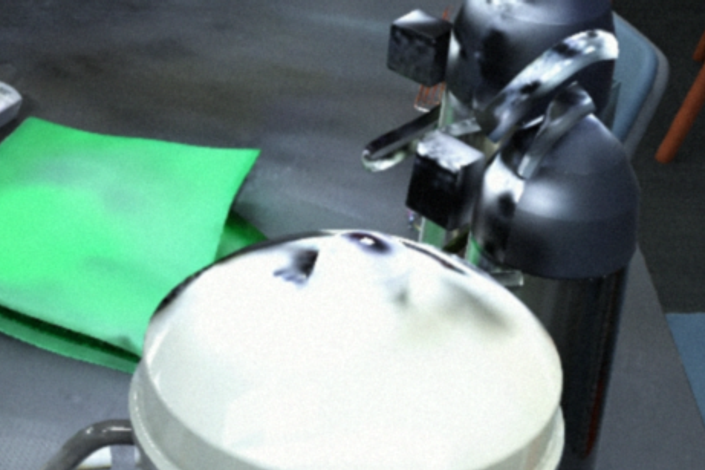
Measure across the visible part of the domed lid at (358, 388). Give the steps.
True span ≈ 22.0 cm
Edges: (130, 388), (561, 388)
Apparent span = 561 - 130 = 431 px
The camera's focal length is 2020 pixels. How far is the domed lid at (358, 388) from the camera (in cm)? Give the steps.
Depth = focal length × true span / apparent span = 2020 × 22.0 / 431 = 103.1 cm
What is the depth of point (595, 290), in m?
1.418
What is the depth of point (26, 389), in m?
1.677
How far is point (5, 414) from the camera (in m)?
1.646
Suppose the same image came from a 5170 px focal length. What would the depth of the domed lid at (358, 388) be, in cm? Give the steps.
Depth = focal length × true span / apparent span = 5170 × 22.0 / 431 = 263.9 cm
